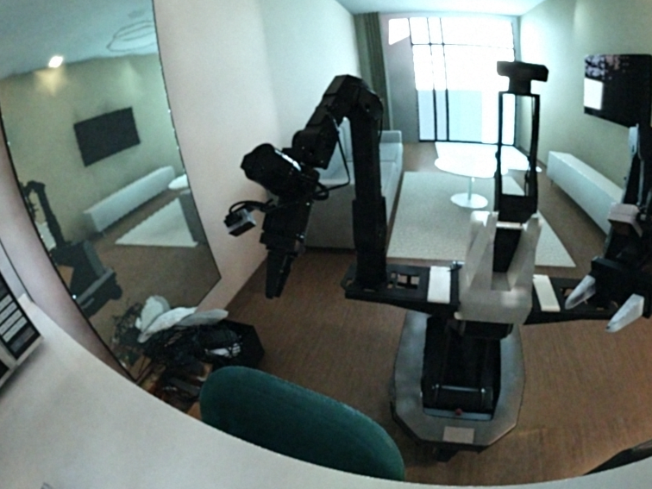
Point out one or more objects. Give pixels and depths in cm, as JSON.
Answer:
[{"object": "black crate", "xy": [228, 334], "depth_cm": 125.1}]

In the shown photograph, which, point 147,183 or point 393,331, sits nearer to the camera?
point 147,183

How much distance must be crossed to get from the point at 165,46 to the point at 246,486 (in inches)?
65.90

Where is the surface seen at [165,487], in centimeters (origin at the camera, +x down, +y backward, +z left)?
(29.7, -22.1, 19.5)

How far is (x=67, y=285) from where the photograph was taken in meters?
0.75

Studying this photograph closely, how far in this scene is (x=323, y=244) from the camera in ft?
7.20

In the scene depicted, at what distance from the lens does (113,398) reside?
0.33 meters

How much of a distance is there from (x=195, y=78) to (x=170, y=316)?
4.153ft

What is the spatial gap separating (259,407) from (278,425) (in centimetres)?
4.4

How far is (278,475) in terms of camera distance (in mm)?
247

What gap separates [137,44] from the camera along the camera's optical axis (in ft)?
2.92

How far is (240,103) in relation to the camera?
5.660 feet

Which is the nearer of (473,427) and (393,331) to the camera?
(473,427)

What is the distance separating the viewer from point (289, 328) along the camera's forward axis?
161.1 cm

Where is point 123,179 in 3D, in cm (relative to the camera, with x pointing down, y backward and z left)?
(-27.4, -98.7, 85.7)

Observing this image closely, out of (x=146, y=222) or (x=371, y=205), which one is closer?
(x=371, y=205)

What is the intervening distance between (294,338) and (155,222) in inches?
37.47

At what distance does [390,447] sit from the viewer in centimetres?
29.2
